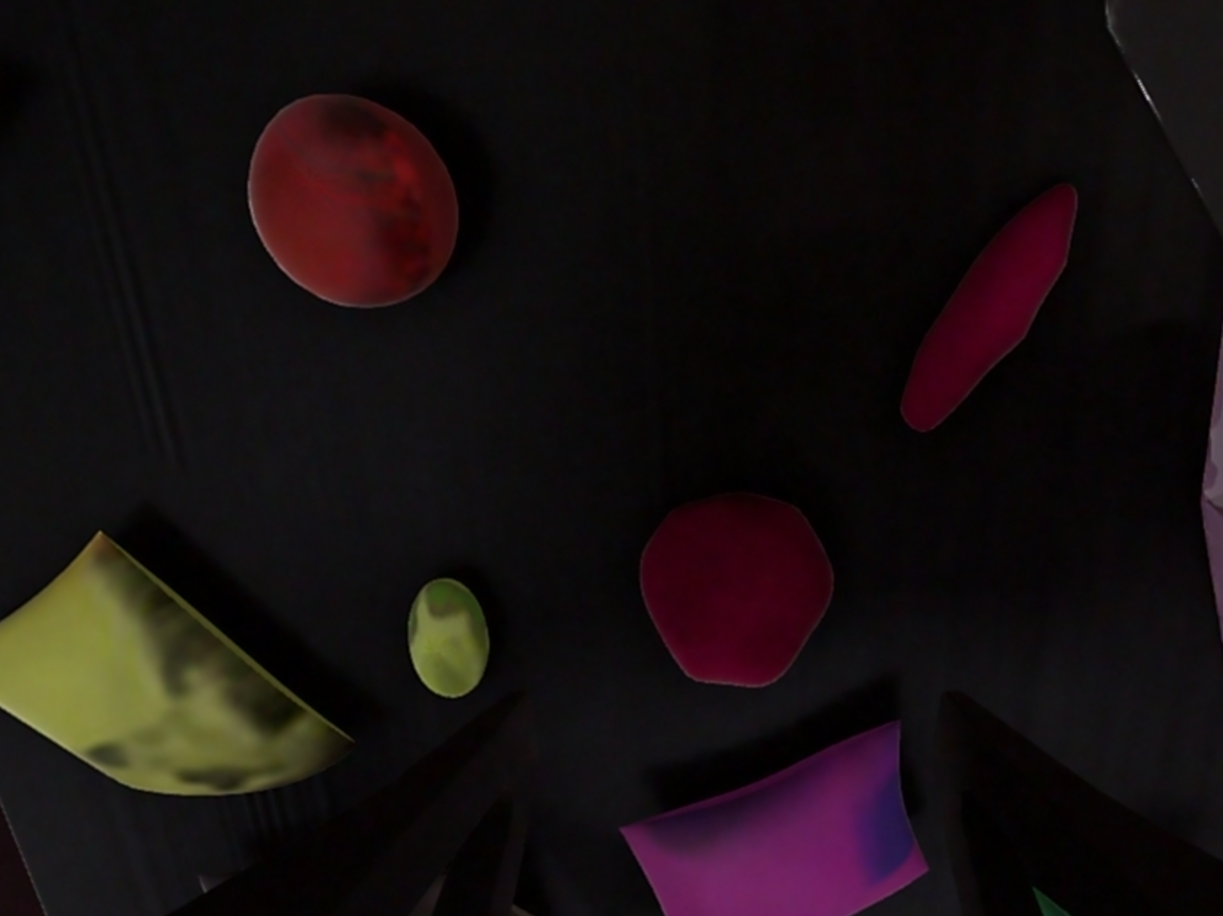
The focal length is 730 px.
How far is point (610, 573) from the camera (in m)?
0.162
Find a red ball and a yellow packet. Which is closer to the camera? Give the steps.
Red ball: pixel (329, 187), depth ≈ 11.2 cm
Yellow packet: pixel (116, 638), depth ≈ 14.8 cm
Compare the depths: 11.2 < 14.8
Closer to the camera: red ball
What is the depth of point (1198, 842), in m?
0.182
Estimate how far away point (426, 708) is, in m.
0.174
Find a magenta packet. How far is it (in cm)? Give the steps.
Location: (838, 821)
Opposite edges: (661, 907), (906, 811)
Apparent span = √((906 − 661)² + (907 − 811)²) = 263 px
Real span ≈ 6.0 cm
Depth = focal length × real span ÷ apparent span = 730 × 6.0 ÷ 263 = 16.7 cm
